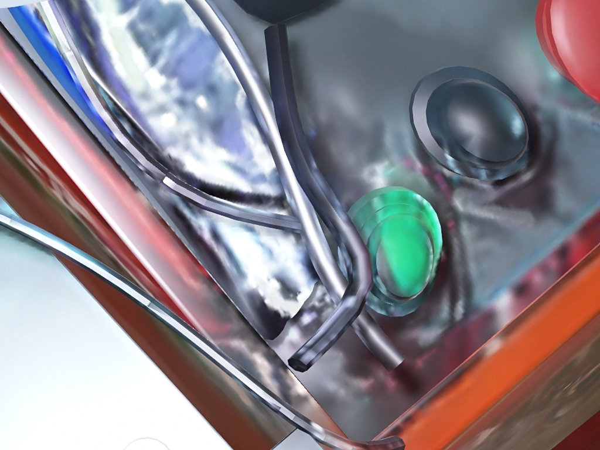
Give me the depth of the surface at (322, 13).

around 0.523m

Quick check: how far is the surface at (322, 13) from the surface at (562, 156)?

around 0.074m

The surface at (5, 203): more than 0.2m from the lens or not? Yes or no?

yes

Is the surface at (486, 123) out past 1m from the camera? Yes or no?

no

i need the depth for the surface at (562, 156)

around 0.537m

